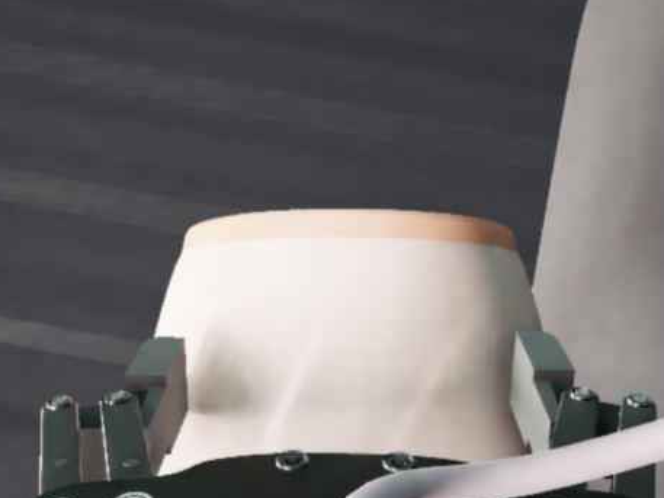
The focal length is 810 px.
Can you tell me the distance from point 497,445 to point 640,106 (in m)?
0.48

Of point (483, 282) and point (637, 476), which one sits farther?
point (483, 282)

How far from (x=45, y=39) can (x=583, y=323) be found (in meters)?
0.70

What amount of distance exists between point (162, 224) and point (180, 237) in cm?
2.8

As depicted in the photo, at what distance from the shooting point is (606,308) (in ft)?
1.92

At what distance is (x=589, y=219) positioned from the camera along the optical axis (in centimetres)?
67.1

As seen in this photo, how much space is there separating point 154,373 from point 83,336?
0.87 metres

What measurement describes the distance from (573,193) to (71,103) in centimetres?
60.0

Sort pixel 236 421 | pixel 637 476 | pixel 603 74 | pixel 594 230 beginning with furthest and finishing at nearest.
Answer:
pixel 603 74, pixel 594 230, pixel 236 421, pixel 637 476

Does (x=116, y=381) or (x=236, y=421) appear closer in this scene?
(x=236, y=421)

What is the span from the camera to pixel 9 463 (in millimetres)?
1007

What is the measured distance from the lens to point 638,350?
51.0cm

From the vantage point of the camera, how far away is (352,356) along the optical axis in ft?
0.58

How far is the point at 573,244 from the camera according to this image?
2.317 feet

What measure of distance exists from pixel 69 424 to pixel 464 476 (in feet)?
0.31

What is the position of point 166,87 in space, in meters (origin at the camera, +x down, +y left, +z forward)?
(-0.193, 0.198, 0.974)

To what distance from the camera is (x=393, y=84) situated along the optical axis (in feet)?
3.13

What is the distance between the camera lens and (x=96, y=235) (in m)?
1.00

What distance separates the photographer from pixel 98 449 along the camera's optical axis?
15.1cm

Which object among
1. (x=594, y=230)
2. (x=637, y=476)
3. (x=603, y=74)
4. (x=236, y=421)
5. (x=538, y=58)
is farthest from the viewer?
(x=538, y=58)

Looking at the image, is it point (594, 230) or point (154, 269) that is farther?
point (154, 269)

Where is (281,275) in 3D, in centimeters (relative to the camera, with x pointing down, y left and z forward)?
(0.6, 1.2, 18.6)

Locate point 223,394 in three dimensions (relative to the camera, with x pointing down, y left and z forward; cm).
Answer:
(3.2, 2.4, 18.2)
